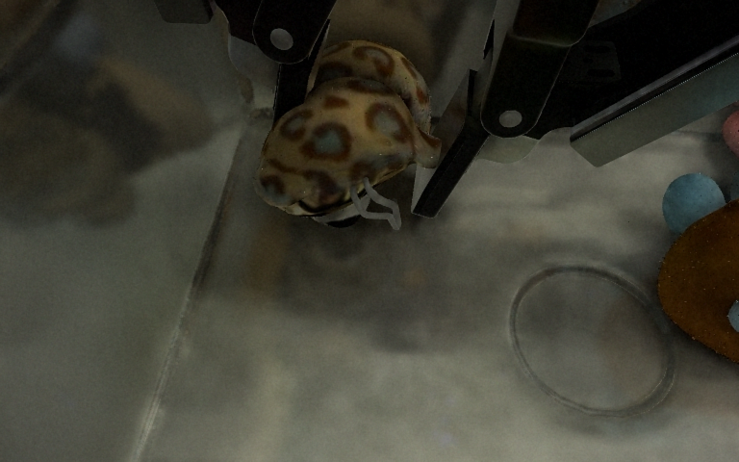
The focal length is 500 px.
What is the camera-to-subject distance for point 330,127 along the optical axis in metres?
0.109

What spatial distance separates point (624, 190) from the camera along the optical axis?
0.150 meters

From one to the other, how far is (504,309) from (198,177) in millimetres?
89

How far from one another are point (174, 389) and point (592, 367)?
0.331 feet

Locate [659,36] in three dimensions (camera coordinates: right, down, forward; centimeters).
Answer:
(5.7, -3.8, 9.7)

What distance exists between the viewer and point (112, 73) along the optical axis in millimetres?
101

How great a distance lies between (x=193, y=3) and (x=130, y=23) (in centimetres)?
2.7

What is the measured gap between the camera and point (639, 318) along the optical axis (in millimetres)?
129

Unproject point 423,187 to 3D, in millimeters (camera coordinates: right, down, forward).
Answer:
(14, -12, 131)

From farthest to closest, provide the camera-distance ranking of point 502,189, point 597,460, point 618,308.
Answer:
point 502,189, point 618,308, point 597,460

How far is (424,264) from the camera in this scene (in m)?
0.137

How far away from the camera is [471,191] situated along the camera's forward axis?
15.0 cm

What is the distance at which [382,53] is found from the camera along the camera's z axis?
128mm

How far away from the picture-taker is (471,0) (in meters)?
0.135

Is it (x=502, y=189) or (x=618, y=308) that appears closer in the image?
(x=618, y=308)

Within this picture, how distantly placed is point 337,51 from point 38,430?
103 millimetres

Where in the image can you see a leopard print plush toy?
(360, 105)

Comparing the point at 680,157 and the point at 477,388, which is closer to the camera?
the point at 477,388
